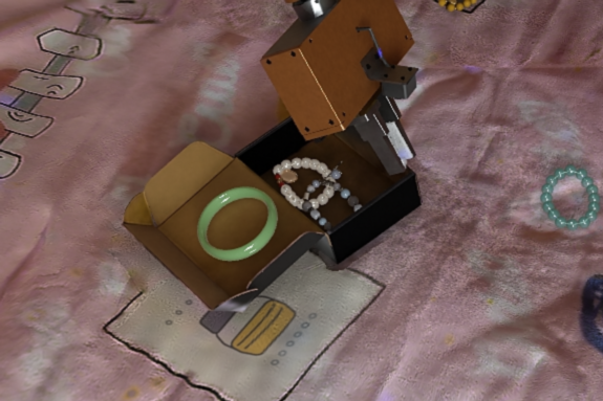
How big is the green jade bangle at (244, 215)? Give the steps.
Actual size ≈ 7.6 cm
Opposite edges: (208, 253), (266, 194)
Apparent size = √((266 − 208)² + (253 − 194)²) = 83 px
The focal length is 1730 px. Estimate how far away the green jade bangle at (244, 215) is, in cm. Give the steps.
Depth = focal length × actual size / apparent size = 1730 × 7.6 / 83 = 158.4 cm
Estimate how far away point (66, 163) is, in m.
1.675
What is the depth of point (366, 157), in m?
1.648
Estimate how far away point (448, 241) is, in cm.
157.8
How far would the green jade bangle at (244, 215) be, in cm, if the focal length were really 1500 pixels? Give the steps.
Depth = focal length × actual size / apparent size = 1500 × 7.6 / 83 = 137.3 cm
